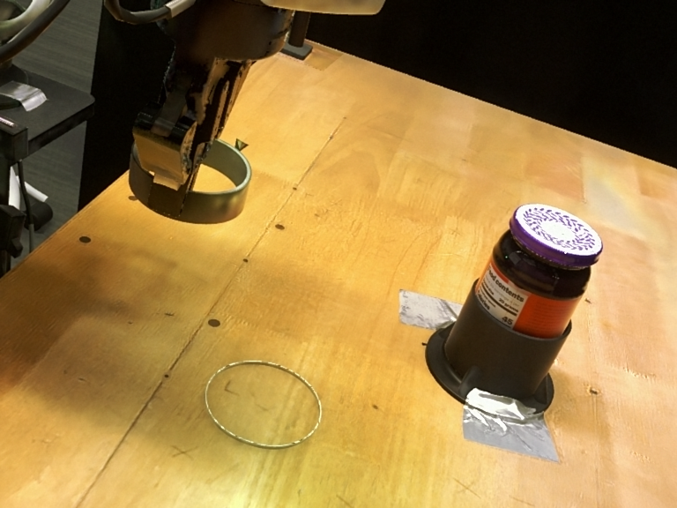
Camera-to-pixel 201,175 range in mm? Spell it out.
seven hundred sixty-seven millimetres

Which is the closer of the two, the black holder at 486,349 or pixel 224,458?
pixel 224,458

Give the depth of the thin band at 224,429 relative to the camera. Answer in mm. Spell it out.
five hundred five millimetres

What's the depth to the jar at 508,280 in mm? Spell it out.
five hundred fifty-seven millimetres

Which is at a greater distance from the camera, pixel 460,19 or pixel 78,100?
pixel 460,19

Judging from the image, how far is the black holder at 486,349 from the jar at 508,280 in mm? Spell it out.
fifty-six millimetres

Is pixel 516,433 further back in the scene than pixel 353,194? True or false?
false

